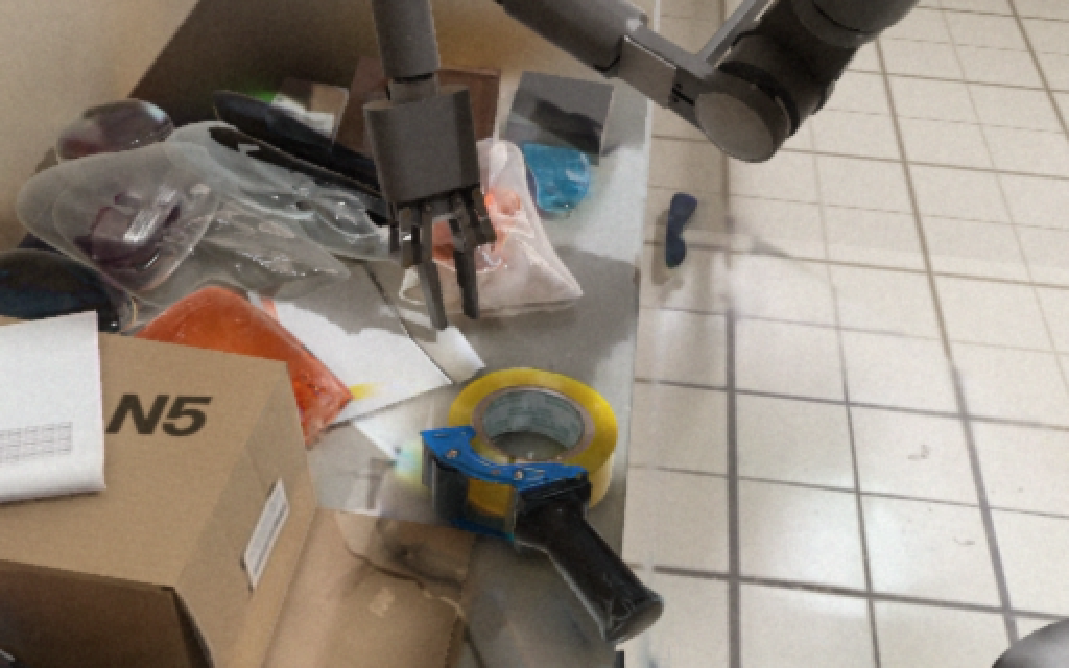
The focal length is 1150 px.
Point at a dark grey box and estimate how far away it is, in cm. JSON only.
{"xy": [573, 107], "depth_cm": 128.6}
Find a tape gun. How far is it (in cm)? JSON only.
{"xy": [460, 451], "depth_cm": 86.2}
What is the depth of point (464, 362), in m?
1.018
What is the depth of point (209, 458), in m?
0.729
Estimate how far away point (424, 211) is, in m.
0.976
